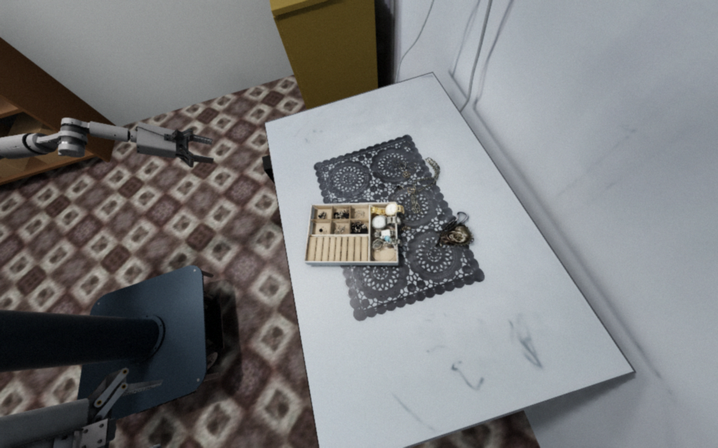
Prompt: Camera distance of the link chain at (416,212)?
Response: Approx. 24.4 inches.

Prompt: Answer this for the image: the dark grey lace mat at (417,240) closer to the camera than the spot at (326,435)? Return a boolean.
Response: False

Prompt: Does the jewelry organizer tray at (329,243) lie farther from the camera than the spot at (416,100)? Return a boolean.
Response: False

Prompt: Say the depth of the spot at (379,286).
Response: Approx. 21.9 inches.

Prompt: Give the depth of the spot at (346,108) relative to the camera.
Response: Approx. 31.7 inches.

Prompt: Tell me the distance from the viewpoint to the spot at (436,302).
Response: Approx. 21.0 inches.

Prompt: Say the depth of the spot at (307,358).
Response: Approx. 20.3 inches.

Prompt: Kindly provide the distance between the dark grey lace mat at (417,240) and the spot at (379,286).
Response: Approx. 5.7 inches.

